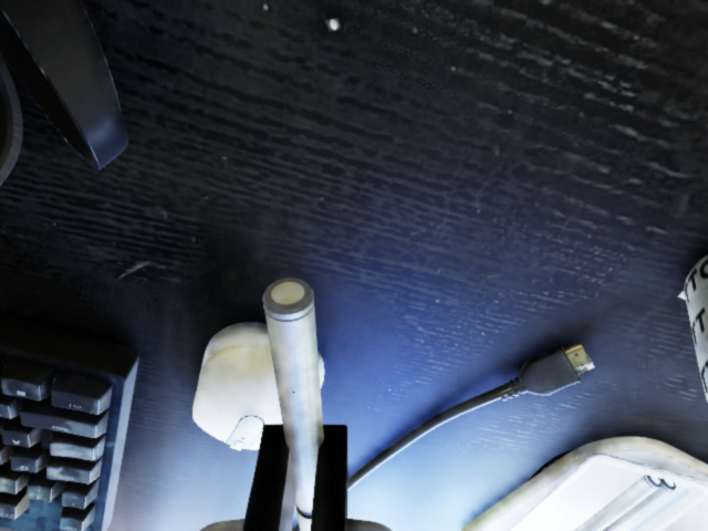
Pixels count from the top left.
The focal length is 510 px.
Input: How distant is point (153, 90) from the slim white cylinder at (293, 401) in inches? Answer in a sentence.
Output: The direct distance between the slim white cylinder at (293, 401) and point (153, 90) works out to 5.7 in.
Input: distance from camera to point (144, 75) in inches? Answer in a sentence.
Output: The estimated depth of point (144, 75) from the camera is 7.6 in.
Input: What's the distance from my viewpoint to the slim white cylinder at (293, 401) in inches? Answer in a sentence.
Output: The camera sees the slim white cylinder at (293, 401) at a depth of 4.2 in.
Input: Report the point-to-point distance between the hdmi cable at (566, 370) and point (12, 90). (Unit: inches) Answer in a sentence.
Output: Measured point to point, the hdmi cable at (566, 370) and point (12, 90) are 10.5 in apart.
